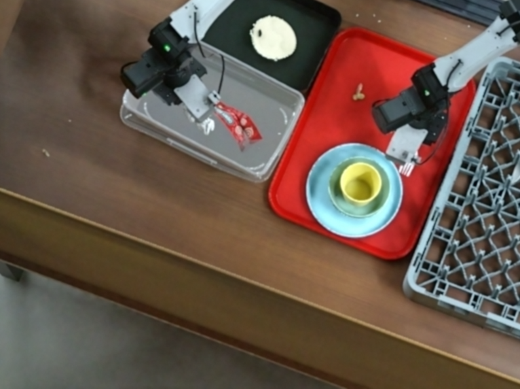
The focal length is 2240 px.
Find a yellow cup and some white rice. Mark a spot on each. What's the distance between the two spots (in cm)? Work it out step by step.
Yellow cup: at (358, 184), depth ≈ 433.6 cm
White rice: at (284, 40), depth ≈ 442.7 cm
Difference across the image ≈ 31.9 cm
Depth difference = 442.7 − 433.6 = 9.1 cm
Distance = √(difference across the image² + depth difference²) = √(31.9² + 9.1²) = 33.2 cm
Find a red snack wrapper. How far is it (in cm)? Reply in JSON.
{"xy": [240, 119], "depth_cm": 437.1}
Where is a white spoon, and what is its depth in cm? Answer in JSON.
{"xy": [518, 172], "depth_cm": 434.7}
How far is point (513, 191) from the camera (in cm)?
436.9
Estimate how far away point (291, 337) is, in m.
3.940
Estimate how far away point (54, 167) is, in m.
4.370
